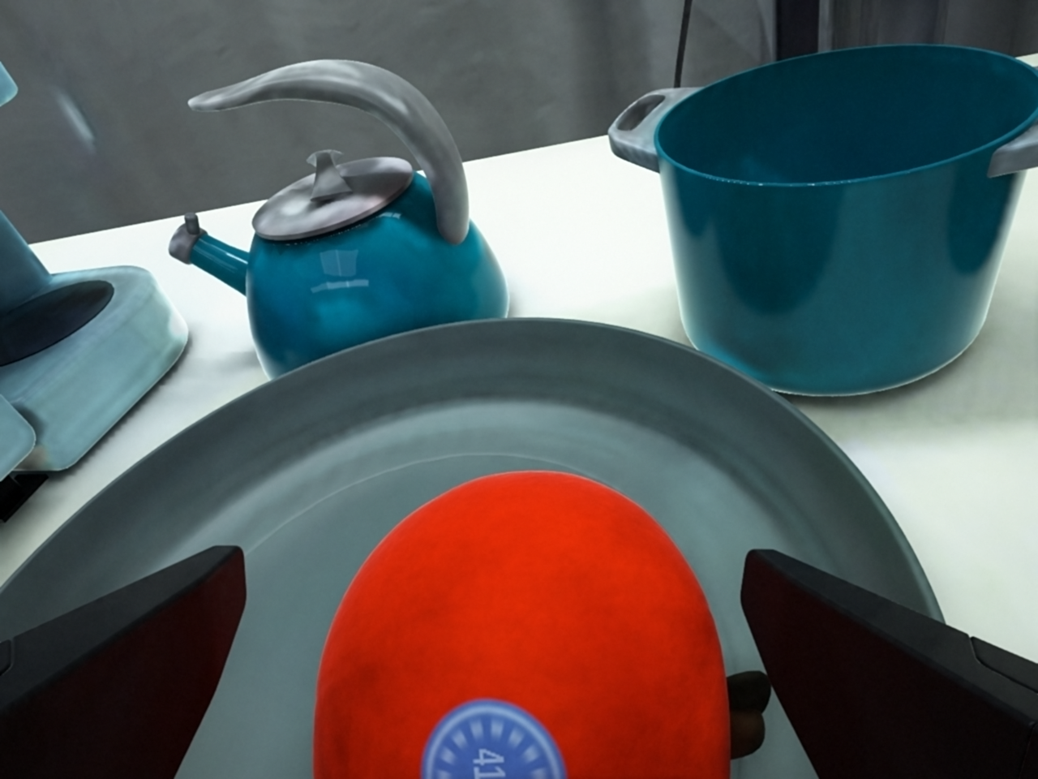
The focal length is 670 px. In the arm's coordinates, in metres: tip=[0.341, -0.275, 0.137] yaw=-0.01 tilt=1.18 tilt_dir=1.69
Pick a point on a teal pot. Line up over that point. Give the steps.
Teal pot: at (924, 161)
Spot straight below the gripper: (582, 765)
Offset right in the image ≈ 0.160 m
Offset up in the image ≈ 0.181 m
Image right, in the arm's axes = (cos(yaw), sin(yaw)) = (cos(-0.01), sin(-0.01)) = (1.000, -0.010)
Image up, in the arm's axes = (-sin(yaw), cos(yaw)) = (0.010, 1.000)
Move = offset right × image right + offset up × image up = 0.160 × (1.000, -0.010) + 0.181 × (0.010, 1.000) = (0.162, 0.179) m
Target = tip + move = (0.341, -0.275) + (0.162, 0.179) = (0.503, -0.096) m
Length of the move = √(0.162² + 0.179²) = 0.241 m
Already lined up (within 0.02 m)? 0.241 ≥ 0.02, so no
